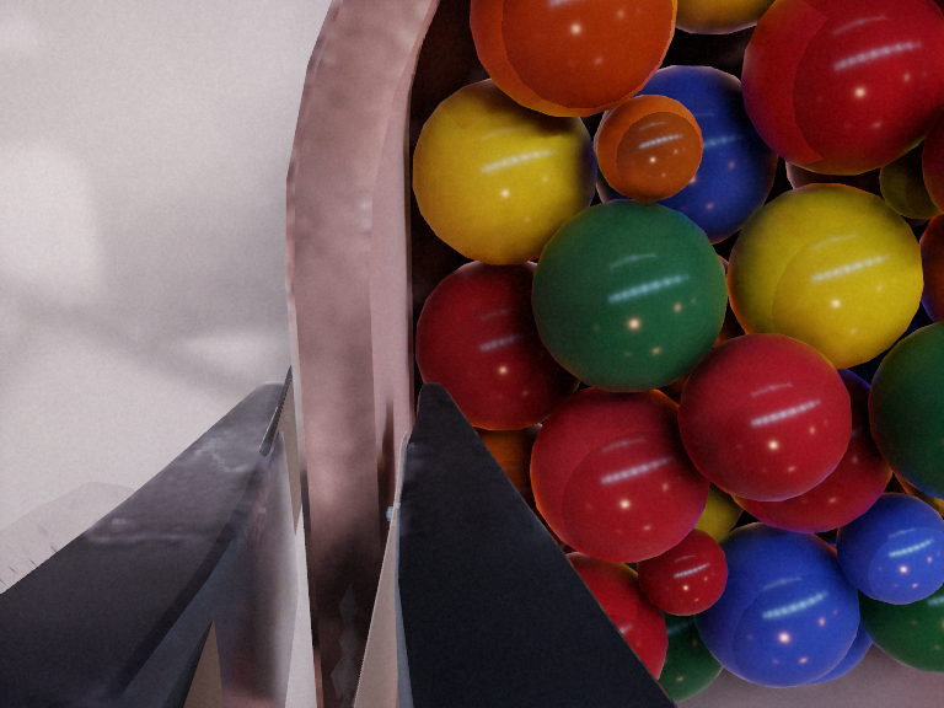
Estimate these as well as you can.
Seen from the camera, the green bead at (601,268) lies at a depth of 4 in.
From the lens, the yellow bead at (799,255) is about 4 in away.
